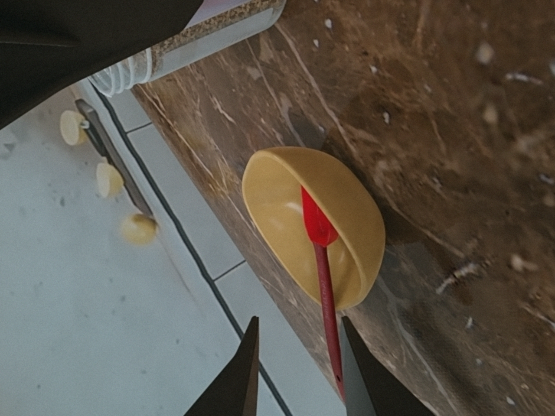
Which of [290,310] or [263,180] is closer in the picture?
[263,180]

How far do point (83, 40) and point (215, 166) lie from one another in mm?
312

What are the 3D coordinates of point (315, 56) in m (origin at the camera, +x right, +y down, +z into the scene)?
(0.018, -0.072, 0.211)

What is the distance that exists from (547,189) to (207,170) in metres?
0.334

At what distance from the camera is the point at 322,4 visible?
0.189 metres

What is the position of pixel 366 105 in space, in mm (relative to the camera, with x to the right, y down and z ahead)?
(40, -46, 200)

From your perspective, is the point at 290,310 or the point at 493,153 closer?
the point at 493,153

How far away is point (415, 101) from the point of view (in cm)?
17.5

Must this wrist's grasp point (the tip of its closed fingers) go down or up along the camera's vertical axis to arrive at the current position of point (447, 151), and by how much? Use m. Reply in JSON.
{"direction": "up", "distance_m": 0.073}

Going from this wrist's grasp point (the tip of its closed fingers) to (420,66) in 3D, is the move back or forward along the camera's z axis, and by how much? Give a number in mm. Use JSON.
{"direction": "back", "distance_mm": 26}

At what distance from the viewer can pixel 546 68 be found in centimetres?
12.9

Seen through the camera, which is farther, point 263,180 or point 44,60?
point 263,180

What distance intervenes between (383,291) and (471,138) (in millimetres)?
139

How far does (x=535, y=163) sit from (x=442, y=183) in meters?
0.043

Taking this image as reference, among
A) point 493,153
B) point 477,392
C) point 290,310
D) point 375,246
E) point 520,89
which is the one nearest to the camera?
point 520,89

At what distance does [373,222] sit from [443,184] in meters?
0.039

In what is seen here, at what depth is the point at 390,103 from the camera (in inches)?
7.38

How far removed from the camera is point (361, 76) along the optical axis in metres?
0.193

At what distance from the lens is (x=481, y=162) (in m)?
0.165

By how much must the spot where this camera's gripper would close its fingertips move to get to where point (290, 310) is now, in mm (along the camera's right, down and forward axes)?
(4, 55, 273)

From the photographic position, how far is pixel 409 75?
6.73 inches

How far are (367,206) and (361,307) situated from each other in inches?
4.96

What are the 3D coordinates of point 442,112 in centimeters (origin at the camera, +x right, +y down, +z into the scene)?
(6.2, -3.6, 16.8)

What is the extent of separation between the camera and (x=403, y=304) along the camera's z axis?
0.878ft

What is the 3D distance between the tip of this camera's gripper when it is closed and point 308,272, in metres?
0.089

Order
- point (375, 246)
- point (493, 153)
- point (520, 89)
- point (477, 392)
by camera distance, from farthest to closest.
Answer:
point (477, 392)
point (375, 246)
point (493, 153)
point (520, 89)

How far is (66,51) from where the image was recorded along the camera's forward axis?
10.3cm
